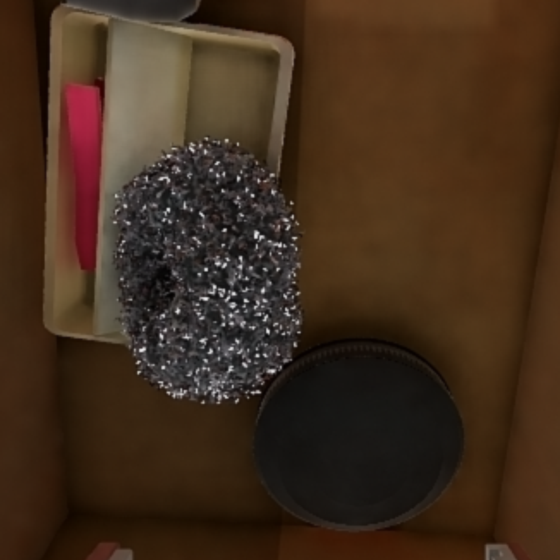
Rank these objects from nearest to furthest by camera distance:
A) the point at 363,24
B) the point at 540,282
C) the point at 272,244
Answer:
the point at 272,244, the point at 363,24, the point at 540,282

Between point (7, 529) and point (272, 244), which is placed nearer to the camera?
point (272, 244)

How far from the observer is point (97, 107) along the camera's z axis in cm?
16.8

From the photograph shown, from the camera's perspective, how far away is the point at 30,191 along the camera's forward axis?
0.194 m

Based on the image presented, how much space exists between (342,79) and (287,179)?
0.130 ft

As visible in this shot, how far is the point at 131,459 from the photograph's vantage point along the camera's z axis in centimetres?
24.2

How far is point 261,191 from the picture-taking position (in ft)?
0.507

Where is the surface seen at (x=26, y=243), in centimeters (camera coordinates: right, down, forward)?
(-8.6, -1.3, 19.5)

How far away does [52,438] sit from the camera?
0.757 ft

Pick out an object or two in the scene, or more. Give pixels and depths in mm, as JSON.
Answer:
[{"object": "black round case", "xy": [356, 437], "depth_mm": 190}, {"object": "steel wool scourer", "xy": [179, 265], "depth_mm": 149}]

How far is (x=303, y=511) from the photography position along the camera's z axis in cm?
21.0

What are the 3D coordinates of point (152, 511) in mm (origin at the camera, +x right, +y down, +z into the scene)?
(-53, 97, 250)

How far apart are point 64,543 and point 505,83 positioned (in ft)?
0.796

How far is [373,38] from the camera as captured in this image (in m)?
0.178

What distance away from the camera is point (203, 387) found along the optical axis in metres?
0.160

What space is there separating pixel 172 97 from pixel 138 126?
0.016m

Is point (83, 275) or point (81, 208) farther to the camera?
point (83, 275)

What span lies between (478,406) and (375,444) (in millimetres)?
57
